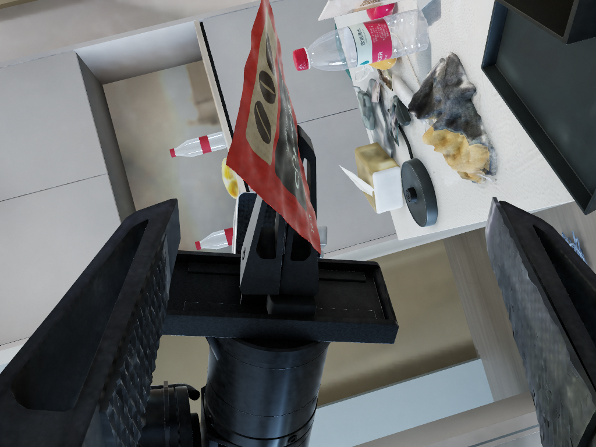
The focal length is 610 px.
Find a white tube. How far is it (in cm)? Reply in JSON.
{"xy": [403, 95], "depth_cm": 107.3}
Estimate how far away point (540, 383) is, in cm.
9.3
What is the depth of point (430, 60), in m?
0.949
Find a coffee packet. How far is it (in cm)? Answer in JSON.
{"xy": [281, 174], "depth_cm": 18.7}
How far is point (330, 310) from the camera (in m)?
0.270
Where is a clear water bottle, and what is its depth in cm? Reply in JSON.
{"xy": [391, 41], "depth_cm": 91.2}
